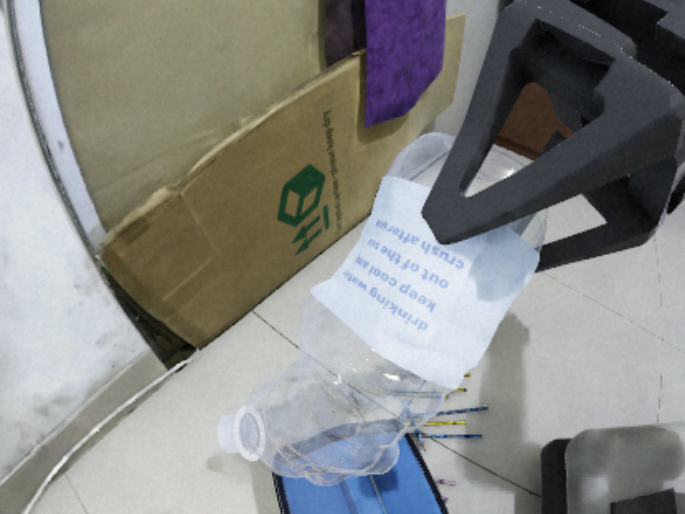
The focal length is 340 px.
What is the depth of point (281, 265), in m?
0.761
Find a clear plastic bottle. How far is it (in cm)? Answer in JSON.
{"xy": [383, 314], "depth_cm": 10.3}
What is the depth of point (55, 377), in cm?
35.4
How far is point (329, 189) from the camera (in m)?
0.758
